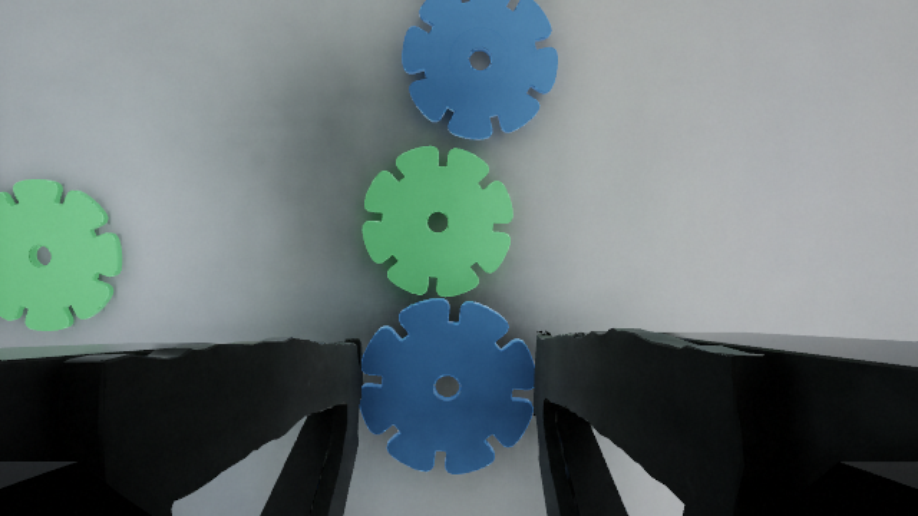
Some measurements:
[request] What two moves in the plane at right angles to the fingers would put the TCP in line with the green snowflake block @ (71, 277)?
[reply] 8.3 cm to the left; 1.3 cm up
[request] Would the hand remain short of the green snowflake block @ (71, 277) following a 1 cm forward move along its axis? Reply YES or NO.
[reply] YES
